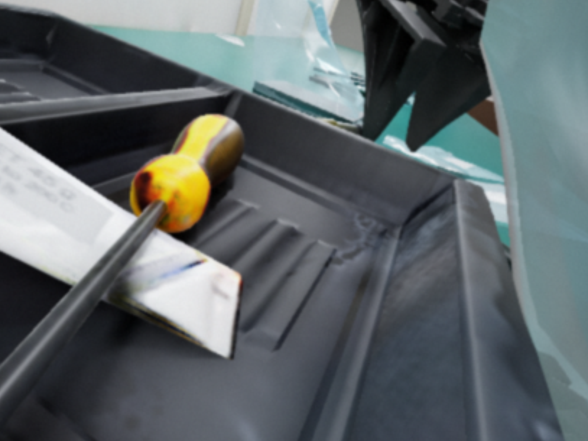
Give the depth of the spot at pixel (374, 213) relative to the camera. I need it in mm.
220 mm
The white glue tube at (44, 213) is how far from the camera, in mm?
84 mm
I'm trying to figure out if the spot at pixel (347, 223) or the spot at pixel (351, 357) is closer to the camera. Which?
The spot at pixel (351, 357)
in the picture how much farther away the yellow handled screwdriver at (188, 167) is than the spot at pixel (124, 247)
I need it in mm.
40 mm
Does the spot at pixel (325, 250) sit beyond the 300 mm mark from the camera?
No
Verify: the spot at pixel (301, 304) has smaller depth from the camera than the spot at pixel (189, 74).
Yes
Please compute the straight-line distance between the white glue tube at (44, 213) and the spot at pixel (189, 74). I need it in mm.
186 mm
